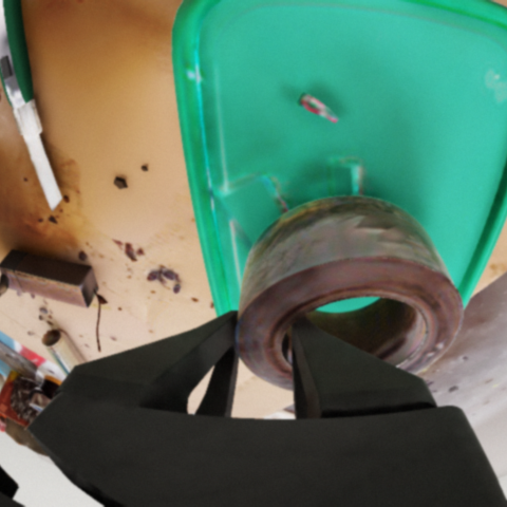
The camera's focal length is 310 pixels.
What distance lies between the tiny red connector at x=318, y=109 and the tips of the gripper?
(1) 1.7 inches (2) 3.3 inches

(2) 3.3 inches

need to line up on the green handled knife at x=12, y=70, how much each way
(1) left 6.8 inches, up 5.5 inches (2) left 6.8 inches, down 5.5 inches (3) right 6.8 inches, down 5.5 inches (4) right 6.8 inches, up 5.5 inches

(1) left 6.8 inches, up 5.5 inches

Robot self-check: advance 1 inch in gripper direction; still short of the green handled knife at x=12, y=70?
(1) Yes (2) No

(1) Yes

